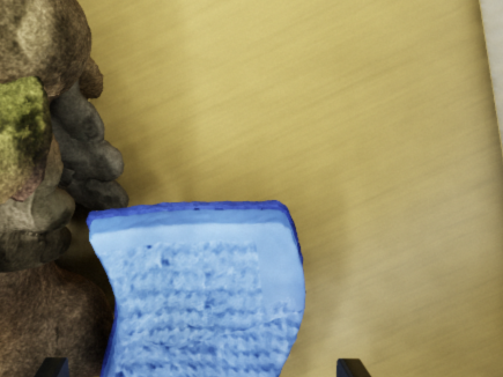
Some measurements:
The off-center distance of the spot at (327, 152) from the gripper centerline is five centimetres right.
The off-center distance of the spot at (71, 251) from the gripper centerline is six centimetres left.
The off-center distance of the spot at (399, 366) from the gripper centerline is nine centimetres right.
